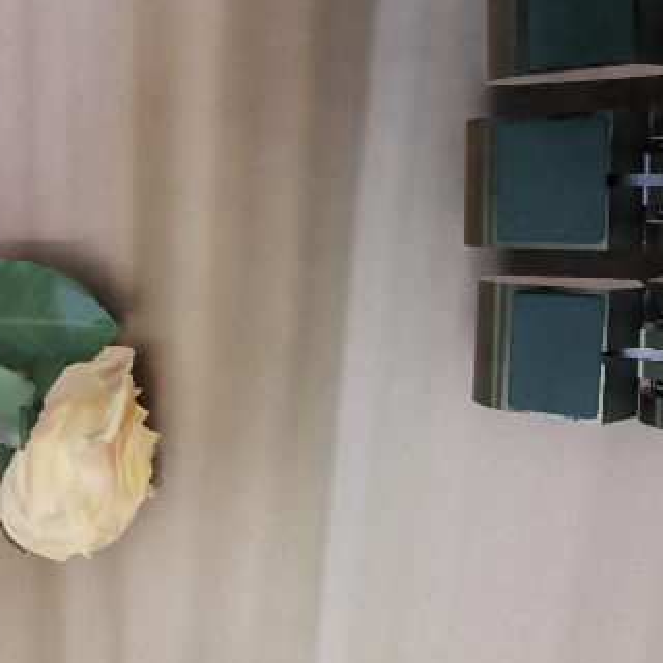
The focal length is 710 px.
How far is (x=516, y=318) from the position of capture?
0.134 metres

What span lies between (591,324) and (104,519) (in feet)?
0.392

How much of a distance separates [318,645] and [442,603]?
39 mm

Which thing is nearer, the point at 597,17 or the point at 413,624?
the point at 597,17

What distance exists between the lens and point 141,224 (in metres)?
0.185

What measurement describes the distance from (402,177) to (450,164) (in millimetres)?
11

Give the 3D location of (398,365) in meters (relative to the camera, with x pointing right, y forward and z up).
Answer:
(0.016, 0.182, -0.008)

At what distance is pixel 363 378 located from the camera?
0.184m

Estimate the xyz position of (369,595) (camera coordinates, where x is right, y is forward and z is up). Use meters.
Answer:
(0.010, 0.202, -0.071)

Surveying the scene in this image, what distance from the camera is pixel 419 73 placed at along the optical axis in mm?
161

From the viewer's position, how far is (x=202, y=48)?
0.552ft

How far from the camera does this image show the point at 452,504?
7.46 inches

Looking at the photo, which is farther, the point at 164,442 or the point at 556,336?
the point at 164,442

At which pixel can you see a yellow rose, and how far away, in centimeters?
(83,429), 16.7 centimeters

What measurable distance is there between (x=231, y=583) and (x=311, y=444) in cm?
5.2

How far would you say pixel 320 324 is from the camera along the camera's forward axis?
0.599 feet

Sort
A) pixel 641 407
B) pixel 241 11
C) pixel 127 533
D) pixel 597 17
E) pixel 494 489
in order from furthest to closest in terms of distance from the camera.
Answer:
pixel 127 533
pixel 494 489
pixel 241 11
pixel 641 407
pixel 597 17

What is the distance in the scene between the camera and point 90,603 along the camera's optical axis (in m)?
0.224
